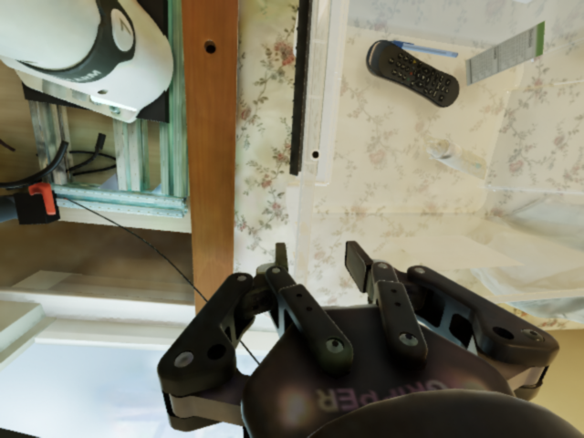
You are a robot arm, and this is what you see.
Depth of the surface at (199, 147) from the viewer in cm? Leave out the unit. 31.6
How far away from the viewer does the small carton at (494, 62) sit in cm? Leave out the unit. 39.4
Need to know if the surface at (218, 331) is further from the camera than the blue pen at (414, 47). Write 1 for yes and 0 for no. 0
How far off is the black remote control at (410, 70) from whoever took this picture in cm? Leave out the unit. 39.0
